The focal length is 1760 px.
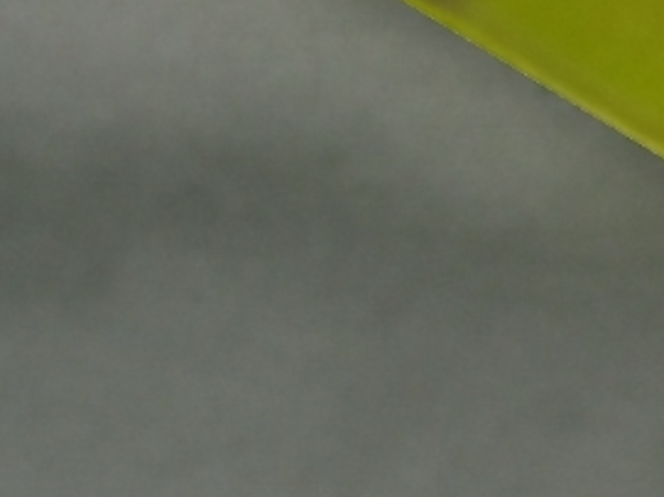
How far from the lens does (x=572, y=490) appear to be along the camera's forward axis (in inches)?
7.98

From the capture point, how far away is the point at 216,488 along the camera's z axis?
199 mm

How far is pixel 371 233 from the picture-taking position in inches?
6.90

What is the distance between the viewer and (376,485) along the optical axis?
0.200 m

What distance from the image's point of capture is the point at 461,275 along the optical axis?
0.180 meters

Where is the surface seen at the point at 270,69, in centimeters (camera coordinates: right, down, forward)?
(-0.6, -1.6, 16.2)

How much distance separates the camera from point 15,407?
18.9 centimetres

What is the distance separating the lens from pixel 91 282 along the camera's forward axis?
0.178 meters

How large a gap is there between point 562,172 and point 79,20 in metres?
0.049

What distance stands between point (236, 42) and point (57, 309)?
38 millimetres

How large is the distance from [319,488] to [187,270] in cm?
3.6

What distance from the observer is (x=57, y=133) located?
0.165 m

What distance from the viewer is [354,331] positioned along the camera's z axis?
18.4 cm

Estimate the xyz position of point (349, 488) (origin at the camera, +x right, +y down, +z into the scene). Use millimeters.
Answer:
(2, 27, 200)

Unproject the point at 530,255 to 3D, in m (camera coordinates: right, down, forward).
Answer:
(0.020, 0.001, 0.178)
